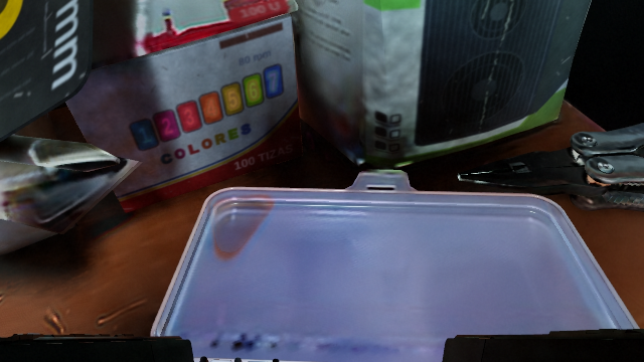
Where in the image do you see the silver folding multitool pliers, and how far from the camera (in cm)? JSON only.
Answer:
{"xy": [591, 187], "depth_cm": 20.2}

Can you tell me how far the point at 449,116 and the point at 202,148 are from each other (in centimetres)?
11.3

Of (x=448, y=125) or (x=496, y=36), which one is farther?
(x=448, y=125)

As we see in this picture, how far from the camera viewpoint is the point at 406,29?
0.172 meters

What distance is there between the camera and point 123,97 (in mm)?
169

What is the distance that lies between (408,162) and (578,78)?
112mm

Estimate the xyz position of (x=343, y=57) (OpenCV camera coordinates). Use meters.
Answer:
(0.009, -0.053, 0.194)

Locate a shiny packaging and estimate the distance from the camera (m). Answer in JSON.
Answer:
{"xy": [58, 174], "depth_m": 0.152}

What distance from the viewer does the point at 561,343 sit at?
0.042 meters

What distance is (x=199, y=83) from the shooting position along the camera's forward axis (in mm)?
181

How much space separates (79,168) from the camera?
5.49 inches

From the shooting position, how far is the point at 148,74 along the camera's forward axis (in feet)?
0.551

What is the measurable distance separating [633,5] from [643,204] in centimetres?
9.3

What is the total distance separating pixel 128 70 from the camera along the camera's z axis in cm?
16.3

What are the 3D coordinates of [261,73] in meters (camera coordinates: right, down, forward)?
(-0.026, -0.045, 0.192)

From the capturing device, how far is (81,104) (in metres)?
0.163

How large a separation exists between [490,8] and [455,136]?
6.6 centimetres

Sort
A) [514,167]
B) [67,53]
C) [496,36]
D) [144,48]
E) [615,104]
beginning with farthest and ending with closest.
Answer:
[615,104]
[514,167]
[496,36]
[144,48]
[67,53]

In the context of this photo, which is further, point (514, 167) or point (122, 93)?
point (514, 167)
